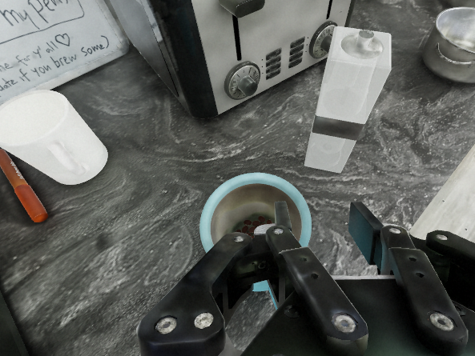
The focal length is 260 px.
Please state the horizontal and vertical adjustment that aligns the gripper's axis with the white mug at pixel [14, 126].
Left 29.3 cm; up 4.5 cm
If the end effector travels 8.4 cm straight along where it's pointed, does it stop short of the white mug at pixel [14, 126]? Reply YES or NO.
YES
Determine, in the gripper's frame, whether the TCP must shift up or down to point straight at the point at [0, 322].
Down
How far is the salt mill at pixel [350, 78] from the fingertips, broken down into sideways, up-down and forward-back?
Right 3.2 cm; up 8.8 cm; forward 5.6 cm
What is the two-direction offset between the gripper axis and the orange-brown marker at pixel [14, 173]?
Left 32.2 cm; down 1.1 cm
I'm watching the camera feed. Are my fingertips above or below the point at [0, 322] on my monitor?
Above
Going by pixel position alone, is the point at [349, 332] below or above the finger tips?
Below
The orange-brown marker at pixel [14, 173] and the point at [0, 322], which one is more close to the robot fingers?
The point at [0, 322]
